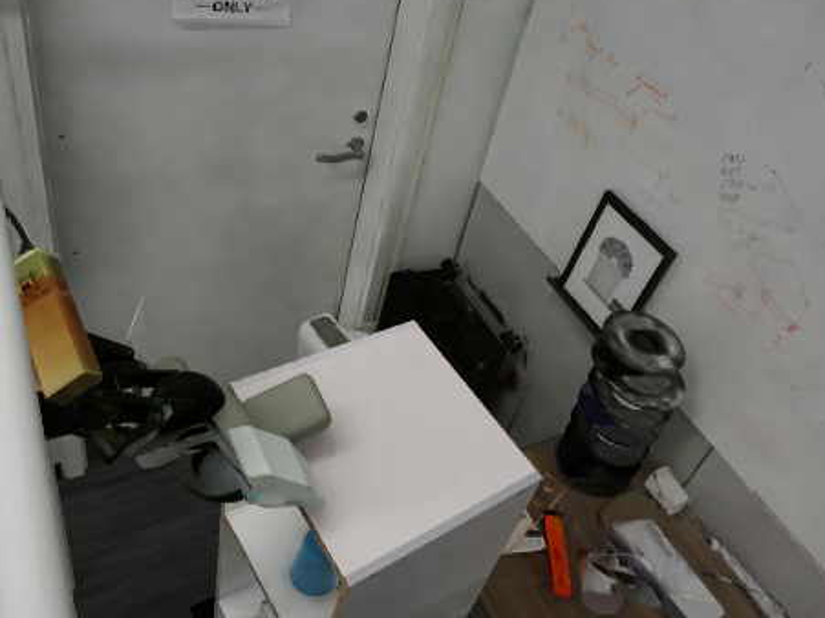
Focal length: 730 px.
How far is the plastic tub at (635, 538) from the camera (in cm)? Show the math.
True size ≈ 11.2 cm
Edge pixels: (644, 588), (682, 557)
Size in the image = √((682 - 644)² + (588 - 557)²) = 49 px
Depth = focal length × true size / size in the image = 730 × 11.2 / 49 = 166.9 cm
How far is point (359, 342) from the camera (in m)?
1.054
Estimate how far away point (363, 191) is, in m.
2.349
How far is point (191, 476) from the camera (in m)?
0.817
